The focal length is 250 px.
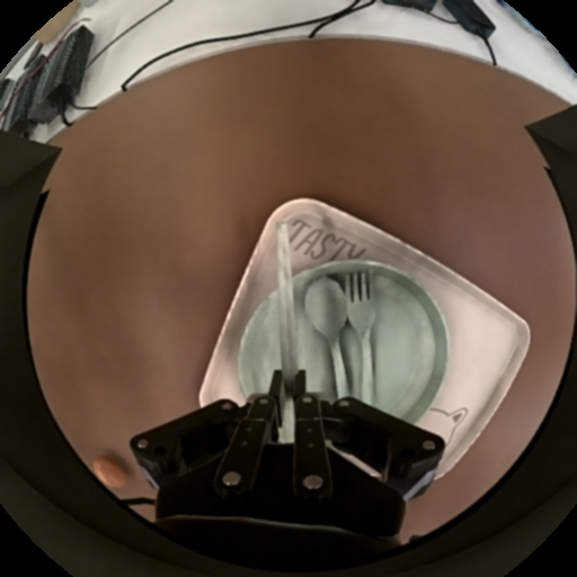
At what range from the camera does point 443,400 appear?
206mm

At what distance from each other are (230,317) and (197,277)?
0.051 meters

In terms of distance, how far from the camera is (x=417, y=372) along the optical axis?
7.89 inches

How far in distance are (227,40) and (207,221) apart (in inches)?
9.08

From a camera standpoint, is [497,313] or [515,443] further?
[515,443]

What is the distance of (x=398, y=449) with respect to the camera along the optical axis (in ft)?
0.236

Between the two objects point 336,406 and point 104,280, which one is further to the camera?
point 104,280

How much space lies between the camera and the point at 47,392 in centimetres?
25.4

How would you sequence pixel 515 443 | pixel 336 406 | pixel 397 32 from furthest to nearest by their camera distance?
pixel 515 443 → pixel 397 32 → pixel 336 406

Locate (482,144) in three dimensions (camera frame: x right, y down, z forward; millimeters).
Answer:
(210, -155, 177)

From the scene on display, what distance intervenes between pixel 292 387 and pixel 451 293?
16.4 centimetres

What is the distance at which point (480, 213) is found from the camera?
18.7 centimetres

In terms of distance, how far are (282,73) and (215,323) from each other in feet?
0.844

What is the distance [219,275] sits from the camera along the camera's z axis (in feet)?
0.690

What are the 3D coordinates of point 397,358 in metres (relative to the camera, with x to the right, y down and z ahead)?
(0.097, 0.063, 0.201)

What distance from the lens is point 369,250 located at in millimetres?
195

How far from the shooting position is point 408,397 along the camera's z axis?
0.663 feet

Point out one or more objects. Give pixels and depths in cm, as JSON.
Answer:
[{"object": "light green spoon", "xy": [325, 313], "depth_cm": 19.8}, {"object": "chopsticks", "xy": [290, 431], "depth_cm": 15.8}, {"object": "light green fork", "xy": [362, 313], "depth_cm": 19.6}, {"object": "brown egg", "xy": [103, 470], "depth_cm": 21.8}]
